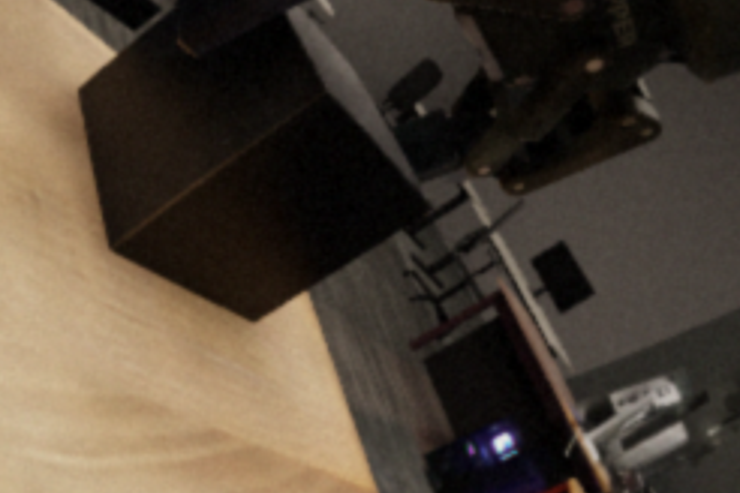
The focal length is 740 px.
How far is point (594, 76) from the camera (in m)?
0.183
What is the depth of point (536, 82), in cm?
19.6
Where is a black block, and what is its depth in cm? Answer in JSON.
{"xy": [248, 226], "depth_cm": 19.3}
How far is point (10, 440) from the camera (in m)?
0.119
